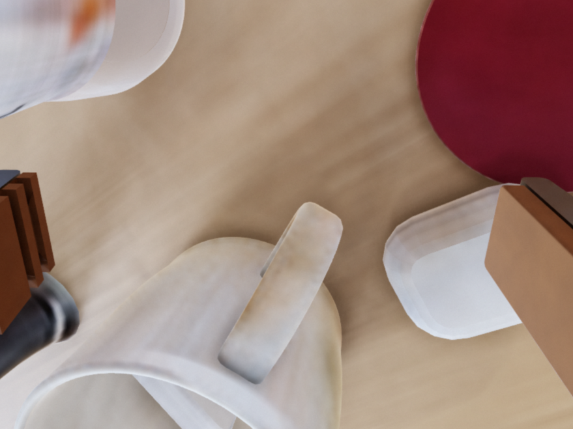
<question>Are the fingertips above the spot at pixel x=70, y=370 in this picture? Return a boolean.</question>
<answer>True</answer>
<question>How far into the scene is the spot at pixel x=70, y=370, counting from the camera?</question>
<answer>Around 11.6 cm</answer>
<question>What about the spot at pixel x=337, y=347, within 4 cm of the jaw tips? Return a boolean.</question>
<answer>False</answer>
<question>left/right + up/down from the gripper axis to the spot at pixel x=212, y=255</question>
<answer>2.1 cm left, 5.5 cm down</answer>
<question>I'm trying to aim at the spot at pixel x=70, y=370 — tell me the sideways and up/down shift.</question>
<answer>4.8 cm left, 5.3 cm down</answer>
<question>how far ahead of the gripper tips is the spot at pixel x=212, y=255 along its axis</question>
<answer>Around 7.6 cm</answer>
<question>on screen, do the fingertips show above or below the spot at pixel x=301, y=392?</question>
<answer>Above</answer>
